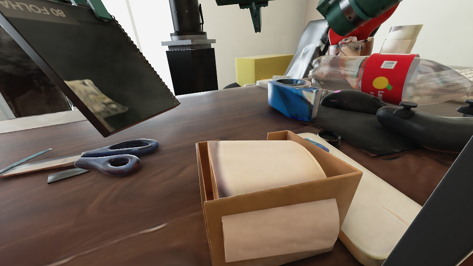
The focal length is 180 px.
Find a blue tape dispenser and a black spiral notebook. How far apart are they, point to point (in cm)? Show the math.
Blue tape dispenser: at (285, 94), depth ≈ 34.2 cm
Black spiral notebook: at (128, 87), depth ≈ 29.1 cm
Difference in the image plane ≈ 27.5 cm
Depth difference = 34.2 − 29.1 = 5.1 cm
Distance = √(difference in the image plane² + depth difference²) = √(27.5² + 5.1²) = 28.0 cm
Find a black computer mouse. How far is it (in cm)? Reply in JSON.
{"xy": [352, 104], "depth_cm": 36.0}
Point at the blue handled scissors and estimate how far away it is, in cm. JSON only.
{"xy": [100, 162], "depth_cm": 22.7}
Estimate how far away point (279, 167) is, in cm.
10.3
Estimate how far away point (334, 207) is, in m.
0.10
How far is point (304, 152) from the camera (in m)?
0.12
